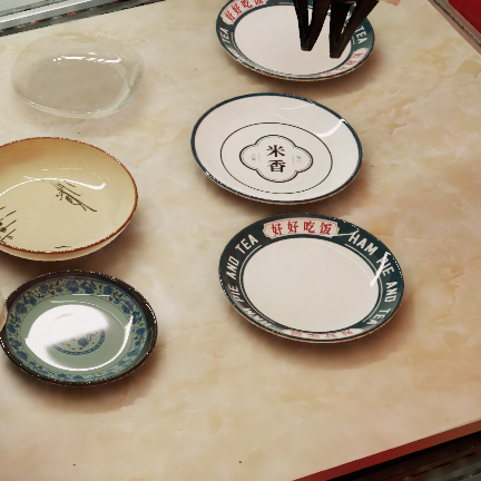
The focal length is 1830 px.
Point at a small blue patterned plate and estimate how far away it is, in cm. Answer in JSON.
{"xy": [89, 316], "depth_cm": 173.4}
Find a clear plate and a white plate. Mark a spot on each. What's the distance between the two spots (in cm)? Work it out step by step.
Clear plate: pixel (84, 86), depth ~ 199.6 cm
White plate: pixel (266, 167), depth ~ 190.3 cm
Offset across the image ~ 21.2 cm
Depth offset = 199.6 - 190.3 = 9.3 cm
Distance = sqrt(offset across the image**2 + depth offset**2) = sqrt(21.2**2 + 9.3**2) = 23.2 cm
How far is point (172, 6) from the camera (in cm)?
211.9
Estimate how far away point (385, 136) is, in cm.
195.9
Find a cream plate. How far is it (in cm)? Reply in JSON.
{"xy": [79, 202], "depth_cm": 185.0}
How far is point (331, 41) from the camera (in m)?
1.85
